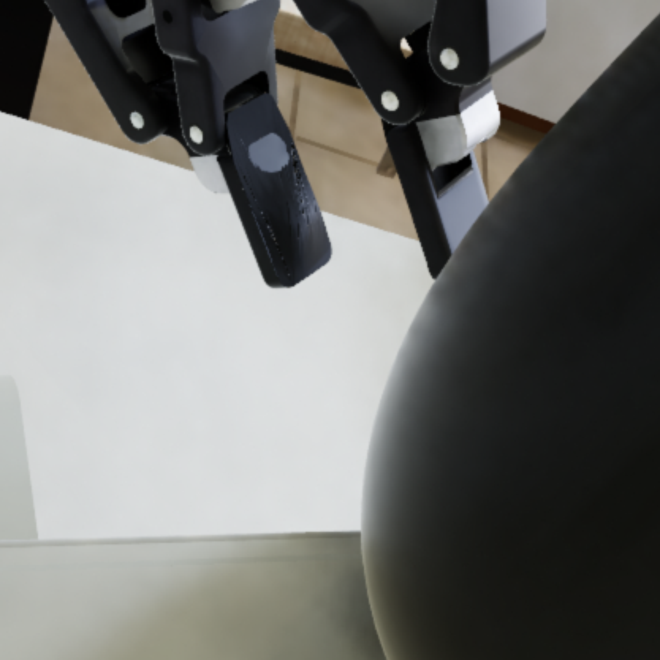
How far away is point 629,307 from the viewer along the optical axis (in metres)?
0.121

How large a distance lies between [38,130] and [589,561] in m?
0.595

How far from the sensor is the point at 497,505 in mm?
135

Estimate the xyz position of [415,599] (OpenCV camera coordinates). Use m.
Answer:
(0.010, 0.032, 0.150)

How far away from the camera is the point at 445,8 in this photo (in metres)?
0.262

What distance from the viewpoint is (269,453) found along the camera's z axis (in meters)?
0.601

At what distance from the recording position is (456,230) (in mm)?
298

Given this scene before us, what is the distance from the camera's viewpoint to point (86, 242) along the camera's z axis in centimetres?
64.3

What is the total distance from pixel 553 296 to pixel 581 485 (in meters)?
0.019

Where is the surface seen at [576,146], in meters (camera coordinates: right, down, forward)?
(0.026, -0.019, 0.137)

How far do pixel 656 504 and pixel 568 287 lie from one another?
0.023m

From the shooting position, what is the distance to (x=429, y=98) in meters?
0.282

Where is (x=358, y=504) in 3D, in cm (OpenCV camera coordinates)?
(1.3, 8.1, 60.1)

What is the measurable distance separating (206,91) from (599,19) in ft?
5.659

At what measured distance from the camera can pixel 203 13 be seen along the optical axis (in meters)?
0.312

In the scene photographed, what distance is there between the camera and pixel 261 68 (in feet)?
1.071

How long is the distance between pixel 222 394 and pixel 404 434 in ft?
1.520

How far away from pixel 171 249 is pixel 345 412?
122mm
